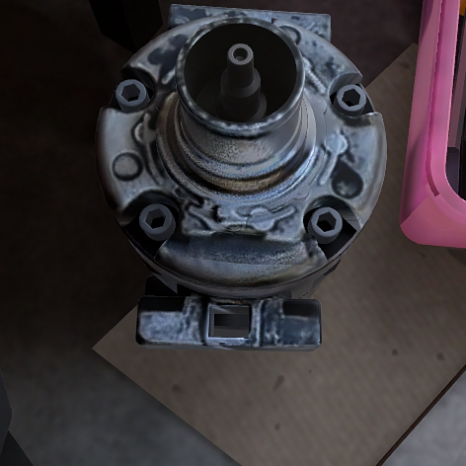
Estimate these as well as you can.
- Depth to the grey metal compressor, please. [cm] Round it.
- 17cm
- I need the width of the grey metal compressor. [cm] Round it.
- 11cm
